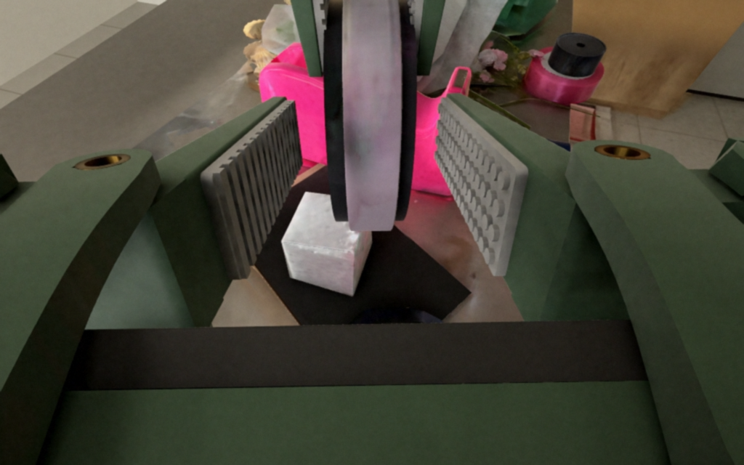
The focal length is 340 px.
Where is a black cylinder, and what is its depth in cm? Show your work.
Pixel: (568, 55)
Edges: (554, 45), (598, 64)
Apparent size = √((598 − 554)² + (64 − 45)²) = 48 px
Physical size ≈ 5.0 cm
Distance from the camera = focal length × physical size / apparent size = 340 × 5.0 / 48 = 35.4 cm
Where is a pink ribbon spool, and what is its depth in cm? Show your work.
Pixel: (560, 85)
Edges: (529, 66), (596, 88)
Apparent size = √((596 − 529)² + (88 − 66)²) = 71 px
Physical size ≈ 7.6 cm
Distance from the camera = focal length × physical size / apparent size = 340 × 7.6 / 71 = 36.4 cm
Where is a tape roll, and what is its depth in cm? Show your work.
Pixel: (388, 59)
Edges: (324, 115), (416, 115)
Apparent size = 416 − 324 = 92 px
Physical size ≈ 2.9 cm
Distance from the camera = focal length × physical size / apparent size = 340 × 2.9 / 92 = 10.7 cm
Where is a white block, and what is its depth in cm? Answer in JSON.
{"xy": [312, 251], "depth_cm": 22.6}
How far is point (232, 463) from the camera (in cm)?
1.7
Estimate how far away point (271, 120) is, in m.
0.088
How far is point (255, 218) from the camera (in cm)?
7.2
